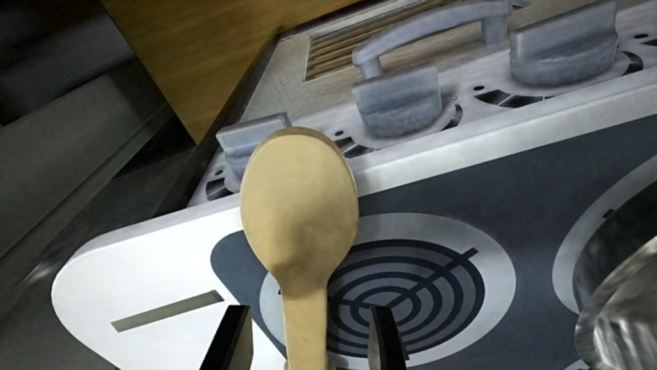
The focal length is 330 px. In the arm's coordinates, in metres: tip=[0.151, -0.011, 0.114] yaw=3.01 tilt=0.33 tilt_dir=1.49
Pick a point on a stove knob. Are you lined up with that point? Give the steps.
Stove knob: at (535, 51)
Going straight down, the gripper lands at: (310, 283)
Gap right in the image ≈ 0.097 m
Gap up in the image ≈ 0.070 m
Image right, in the arm's axes = (cos(yaw), sin(yaw)) = (cos(3.01), sin(3.01)) = (-0.991, 0.131)
Image up, in the arm's axes = (-sin(yaw), cos(yaw)) = (-0.131, -0.991)
Move = gap right × image right + gap up × image up = 0.097 × (-0.991, 0.131) + 0.070 × (-0.131, -0.991) = (-0.105, -0.057) m
New position = tip + move = (0.151, -0.011) + (-0.105, -0.057) = (0.046, -0.068) m
Length of the move = √((-0.105)² + (-0.057)²) = 0.119 m
Lined up (within 0.02 m)? 0.119 ≥ 0.02, so no
